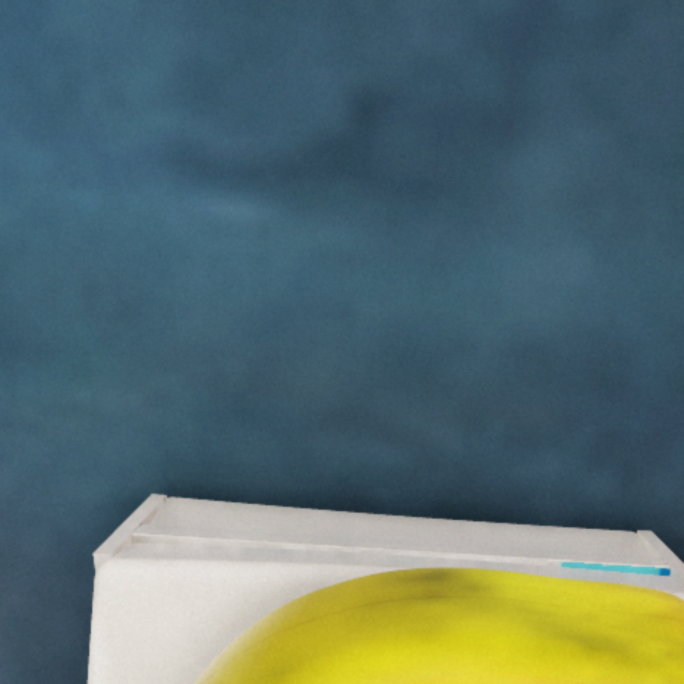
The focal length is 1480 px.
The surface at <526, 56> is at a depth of 18.6 cm.
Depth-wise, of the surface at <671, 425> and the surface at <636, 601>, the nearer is the surface at <636, 601>.
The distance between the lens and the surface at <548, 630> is 12.4 cm.
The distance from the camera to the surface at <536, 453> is 18.9 cm.
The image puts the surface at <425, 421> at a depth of 18.9 cm.
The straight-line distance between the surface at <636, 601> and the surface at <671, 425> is 5.8 cm.
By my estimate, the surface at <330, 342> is 18.9 cm from the camera.
